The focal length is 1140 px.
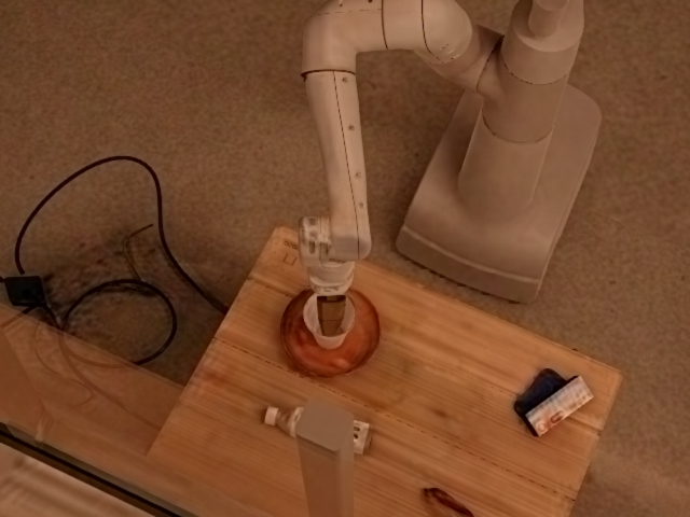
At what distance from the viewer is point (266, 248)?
2476 mm

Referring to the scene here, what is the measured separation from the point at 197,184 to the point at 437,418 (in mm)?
1058

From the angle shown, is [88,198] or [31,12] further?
[31,12]

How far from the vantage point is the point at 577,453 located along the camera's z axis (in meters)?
2.298

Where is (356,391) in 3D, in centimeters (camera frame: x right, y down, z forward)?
(2.3, 27.3, 234.6)

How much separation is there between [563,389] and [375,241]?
0.821 metres

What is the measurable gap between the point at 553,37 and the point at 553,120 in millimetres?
289

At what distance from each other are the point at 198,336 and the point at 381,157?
693 millimetres

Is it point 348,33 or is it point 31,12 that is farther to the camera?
point 31,12

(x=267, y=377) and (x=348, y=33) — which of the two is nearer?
(x=348, y=33)

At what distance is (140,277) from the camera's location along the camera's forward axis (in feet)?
9.604

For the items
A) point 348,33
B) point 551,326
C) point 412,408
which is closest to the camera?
point 348,33

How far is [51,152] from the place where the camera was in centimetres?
307.4

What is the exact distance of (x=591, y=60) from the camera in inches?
126.64

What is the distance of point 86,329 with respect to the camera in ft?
9.409

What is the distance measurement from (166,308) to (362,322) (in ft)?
2.299

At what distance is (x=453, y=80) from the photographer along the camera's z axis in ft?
7.472

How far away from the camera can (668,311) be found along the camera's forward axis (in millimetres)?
2907

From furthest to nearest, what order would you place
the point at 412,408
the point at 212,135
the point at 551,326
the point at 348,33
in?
the point at 212,135 > the point at 551,326 > the point at 412,408 > the point at 348,33

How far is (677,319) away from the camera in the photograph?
2.899 m

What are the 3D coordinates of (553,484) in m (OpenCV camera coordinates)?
(0.415, 0.449, 2.273)

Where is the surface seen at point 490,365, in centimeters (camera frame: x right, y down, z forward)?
(30.1, 22.3, 237.3)

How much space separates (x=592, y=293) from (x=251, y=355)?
1000mm
